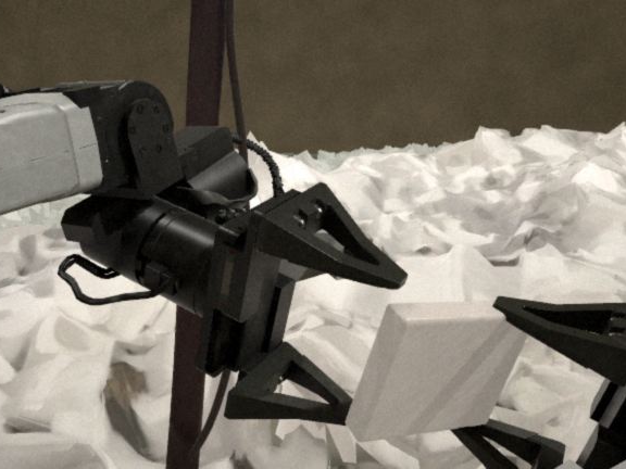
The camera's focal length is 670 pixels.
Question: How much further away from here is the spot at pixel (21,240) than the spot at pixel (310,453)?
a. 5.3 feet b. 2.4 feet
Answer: b

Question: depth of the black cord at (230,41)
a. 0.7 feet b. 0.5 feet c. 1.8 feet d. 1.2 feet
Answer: c

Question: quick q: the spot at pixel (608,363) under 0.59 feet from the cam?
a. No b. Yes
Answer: a

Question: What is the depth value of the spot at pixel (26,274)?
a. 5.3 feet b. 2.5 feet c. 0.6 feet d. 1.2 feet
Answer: a

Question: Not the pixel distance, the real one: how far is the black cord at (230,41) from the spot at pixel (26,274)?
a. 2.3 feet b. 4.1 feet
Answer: b

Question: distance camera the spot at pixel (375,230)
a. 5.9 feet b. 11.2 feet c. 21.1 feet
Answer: a

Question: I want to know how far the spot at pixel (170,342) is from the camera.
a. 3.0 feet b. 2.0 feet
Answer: a

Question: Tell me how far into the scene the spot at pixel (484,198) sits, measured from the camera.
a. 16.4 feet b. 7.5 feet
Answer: b

